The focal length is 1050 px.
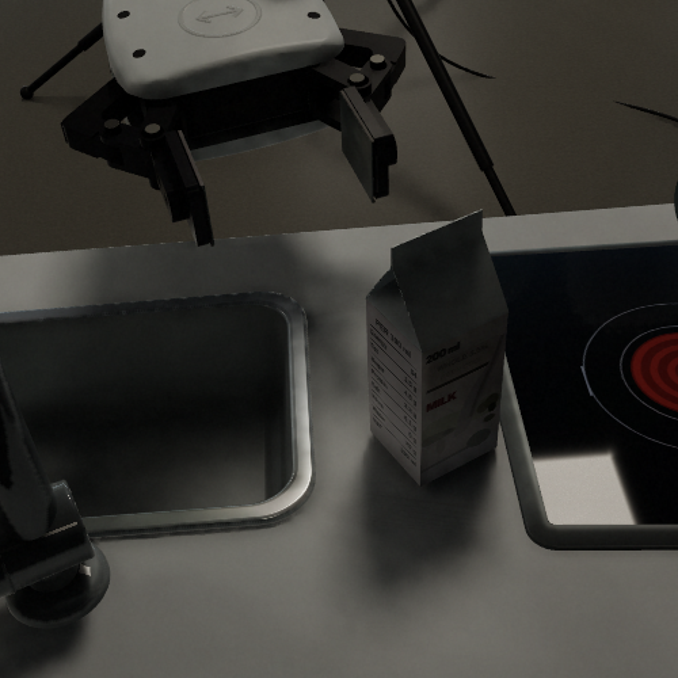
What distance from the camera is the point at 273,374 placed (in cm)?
51.7

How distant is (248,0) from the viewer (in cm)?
48.2

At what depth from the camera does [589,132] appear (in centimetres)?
152.7

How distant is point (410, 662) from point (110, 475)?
19.6 centimetres

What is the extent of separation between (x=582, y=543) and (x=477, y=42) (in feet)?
4.905

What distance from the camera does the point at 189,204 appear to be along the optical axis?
16.31 inches

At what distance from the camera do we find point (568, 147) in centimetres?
150.0

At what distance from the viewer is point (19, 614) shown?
372 millimetres

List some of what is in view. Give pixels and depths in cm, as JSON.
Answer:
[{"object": "milk carton", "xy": [448, 274], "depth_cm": 36.6}]

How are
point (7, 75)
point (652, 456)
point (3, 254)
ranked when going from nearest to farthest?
1. point (652, 456)
2. point (3, 254)
3. point (7, 75)

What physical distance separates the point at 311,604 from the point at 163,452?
0.154 m

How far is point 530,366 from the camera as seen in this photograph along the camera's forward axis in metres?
0.452

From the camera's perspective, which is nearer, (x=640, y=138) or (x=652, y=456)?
(x=652, y=456)

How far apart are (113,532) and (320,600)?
8.5 cm

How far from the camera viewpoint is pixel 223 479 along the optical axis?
19.17 inches

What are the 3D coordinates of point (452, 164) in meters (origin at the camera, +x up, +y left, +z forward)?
(0.246, -0.160, 1.482)

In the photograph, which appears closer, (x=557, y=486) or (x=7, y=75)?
(x=557, y=486)

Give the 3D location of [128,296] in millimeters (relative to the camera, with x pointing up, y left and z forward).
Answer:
(21, 103, 510)
